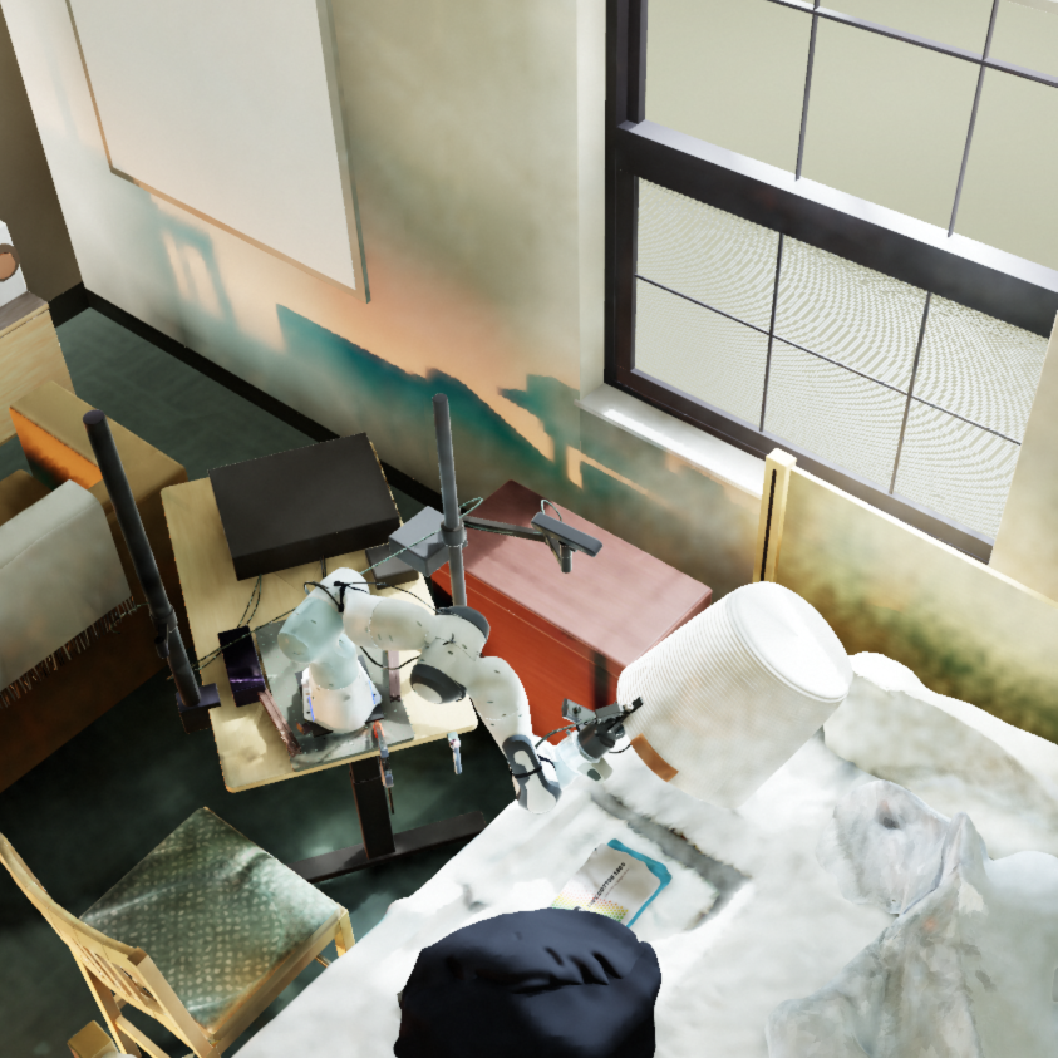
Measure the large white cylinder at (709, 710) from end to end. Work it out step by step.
Actual span ~ 52.0 cm
Edges: (651, 769), (813, 607)
Apparent span = sqrt((813 - 651)**2 + (769 - 607)**2) = 229 px
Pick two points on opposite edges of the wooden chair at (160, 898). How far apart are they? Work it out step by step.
Actual span ~ 48.0 cm
Edges: (81, 971), (237, 829)
Apparent span = sqrt((237 - 81)**2 + (971 - 829)**2) = 211 px
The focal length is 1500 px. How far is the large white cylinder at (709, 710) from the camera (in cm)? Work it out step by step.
Depth = focal length * actual span / apparent span = 1500 * 52.0 / 229 = 340.6 cm
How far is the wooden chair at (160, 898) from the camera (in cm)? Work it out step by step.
Depth = focal length * actual span / apparent span = 1500 * 48.0 / 211 = 341.2 cm
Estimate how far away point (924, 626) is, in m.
3.654
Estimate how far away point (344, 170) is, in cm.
434.3
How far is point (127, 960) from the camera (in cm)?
285.1
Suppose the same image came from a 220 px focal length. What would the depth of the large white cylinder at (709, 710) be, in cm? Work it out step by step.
Depth = focal length * actual span / apparent span = 220 * 52.0 / 229 = 50.0 cm
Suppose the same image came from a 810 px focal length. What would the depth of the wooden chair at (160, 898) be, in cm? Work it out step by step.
Depth = focal length * actual span / apparent span = 810 * 48.0 / 211 = 184.3 cm
